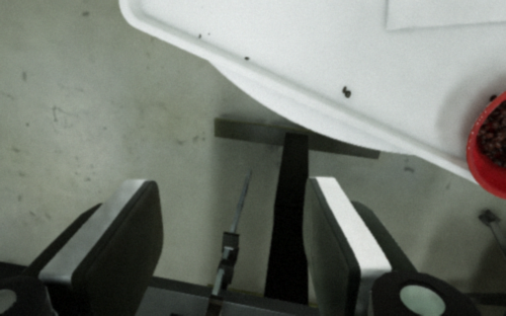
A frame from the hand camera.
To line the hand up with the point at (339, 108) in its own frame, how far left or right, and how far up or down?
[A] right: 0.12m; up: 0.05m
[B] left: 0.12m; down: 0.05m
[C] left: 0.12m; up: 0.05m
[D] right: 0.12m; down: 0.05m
[D] right: 0.12m; down: 0.05m
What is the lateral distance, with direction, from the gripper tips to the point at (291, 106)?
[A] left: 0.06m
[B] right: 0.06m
[B] right: 0.06m
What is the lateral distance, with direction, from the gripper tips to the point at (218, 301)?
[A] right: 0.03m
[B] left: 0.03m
[B] left: 0.03m
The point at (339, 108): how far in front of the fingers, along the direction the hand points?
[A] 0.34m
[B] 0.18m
[A] 0.34m
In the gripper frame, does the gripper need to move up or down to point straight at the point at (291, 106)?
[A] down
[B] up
[A] down
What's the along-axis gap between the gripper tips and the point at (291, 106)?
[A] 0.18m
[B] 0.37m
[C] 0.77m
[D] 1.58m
[B] 0.37m
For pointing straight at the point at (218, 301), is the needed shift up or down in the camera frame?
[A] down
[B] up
[A] down
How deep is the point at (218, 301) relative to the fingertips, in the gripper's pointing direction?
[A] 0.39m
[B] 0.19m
[B] 0.19m
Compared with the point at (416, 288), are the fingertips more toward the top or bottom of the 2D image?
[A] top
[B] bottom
[A] top
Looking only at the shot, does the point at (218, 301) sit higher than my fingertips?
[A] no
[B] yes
[A] no
